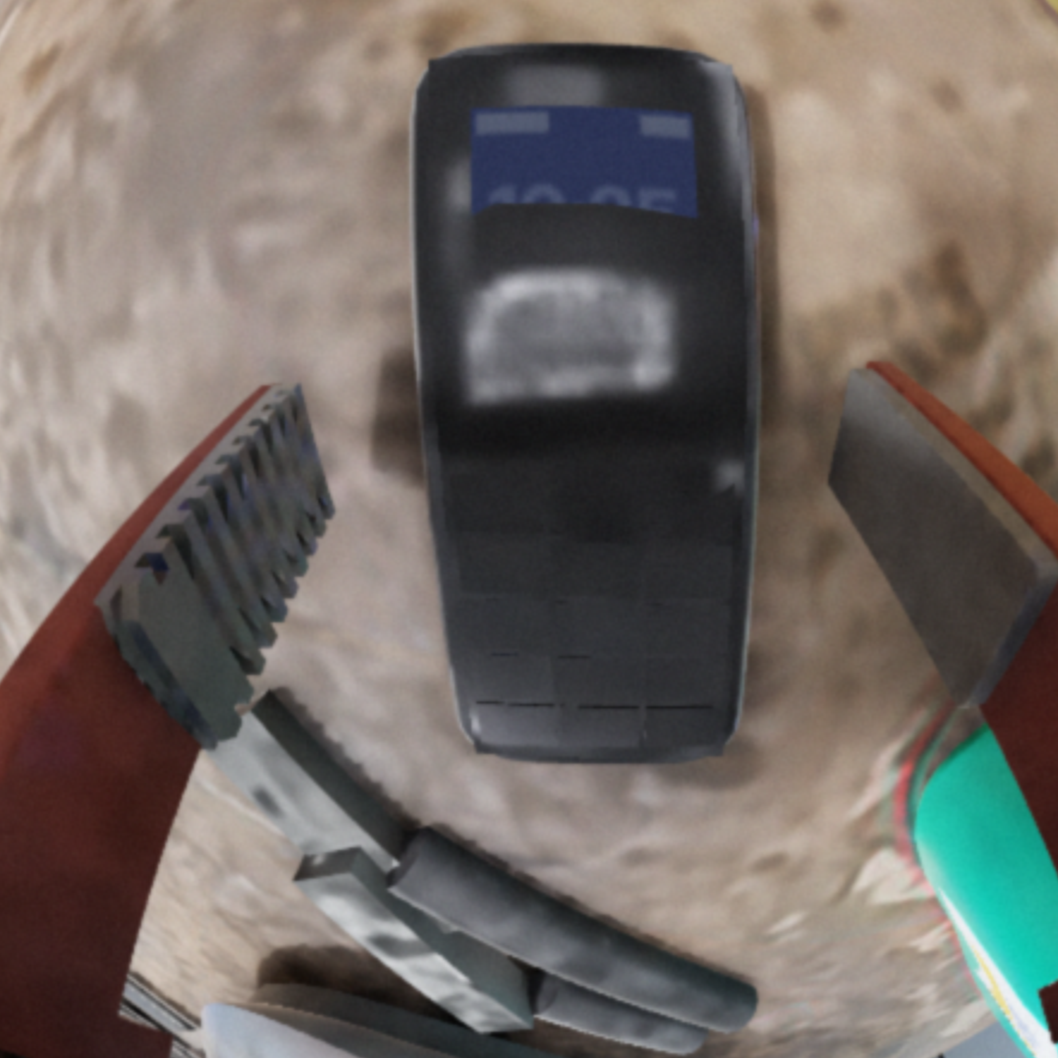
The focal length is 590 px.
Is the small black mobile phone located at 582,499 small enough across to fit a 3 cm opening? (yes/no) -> no
